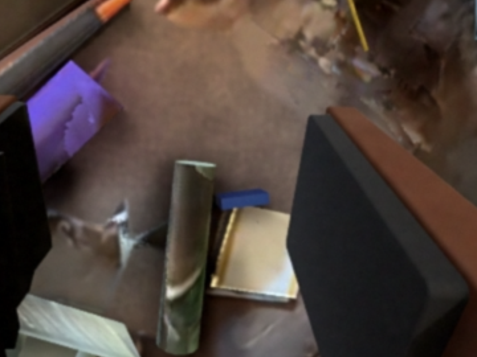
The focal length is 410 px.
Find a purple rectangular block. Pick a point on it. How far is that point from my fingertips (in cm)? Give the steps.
Where the fingertips would meet: pixel (172, 180), depth ~ 6.6 cm
Purple rectangular block: pixel (78, 109), depth ~ 13.6 cm
Ahead = object depth - fingertip depth = 13.6 - 6.6 = 7.0 cm
Right of the fingertips ~ -3.5 cm
Down from the fingertips ~ -2.0 cm
Straight-line distance = sqrt(ahead**2 + right**2 + down**2) = sqrt(7.0**2 + (-3.5)**2 + (-2.0)**2) = 8.1 cm
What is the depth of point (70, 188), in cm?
14.8
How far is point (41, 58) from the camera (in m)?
0.131
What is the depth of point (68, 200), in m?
0.148
